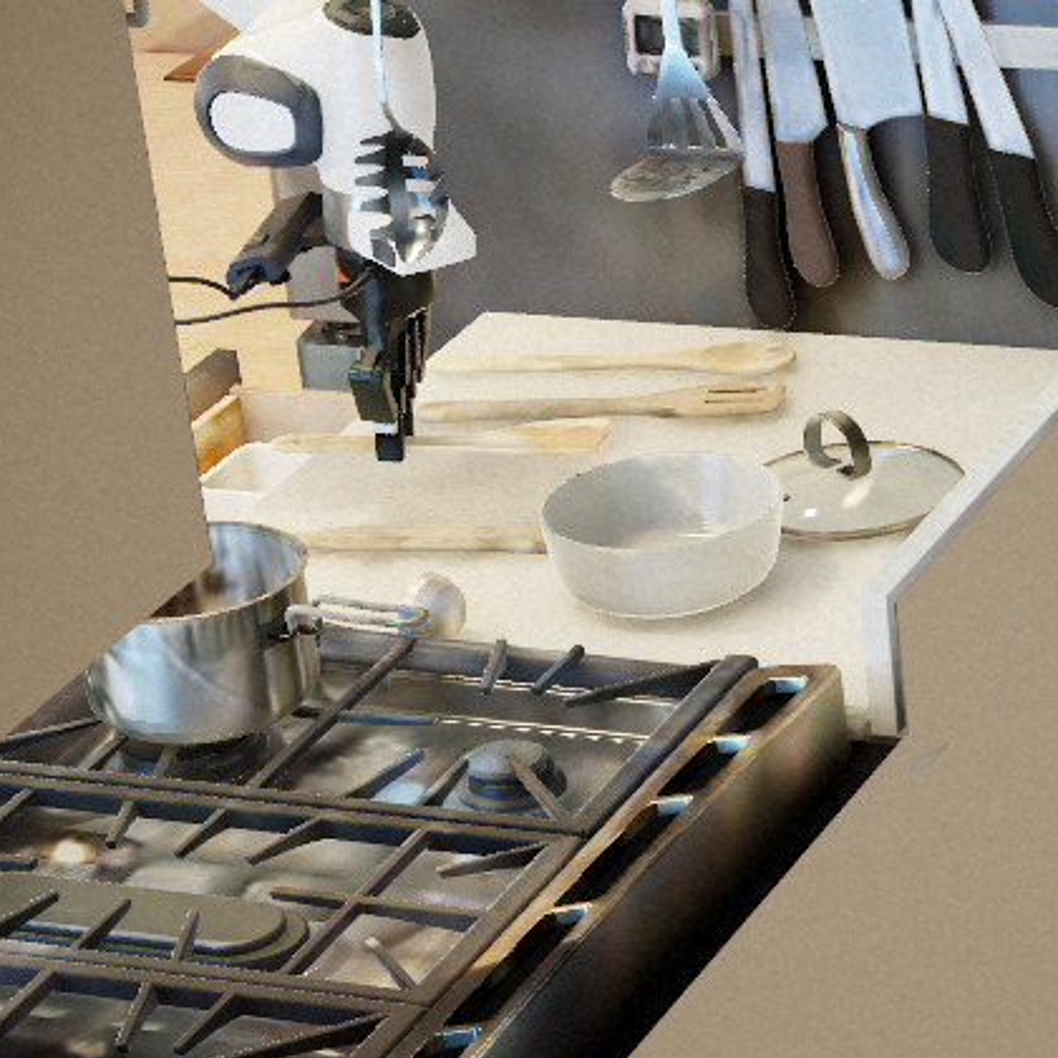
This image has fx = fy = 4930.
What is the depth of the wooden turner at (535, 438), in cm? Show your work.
Physical span ~ 15.6 cm
Opposite edges: (405, 447), (606, 434)
Span in the image = sqrt((606 - 405)**2 + (447 - 434)**2) = 201 px
Distance = focal length * physical span / span in the image = 4930 * 15.6 / 201 = 382.6 cm
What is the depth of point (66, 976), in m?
3.018
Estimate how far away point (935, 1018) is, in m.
3.405
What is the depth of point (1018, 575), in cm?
348.0
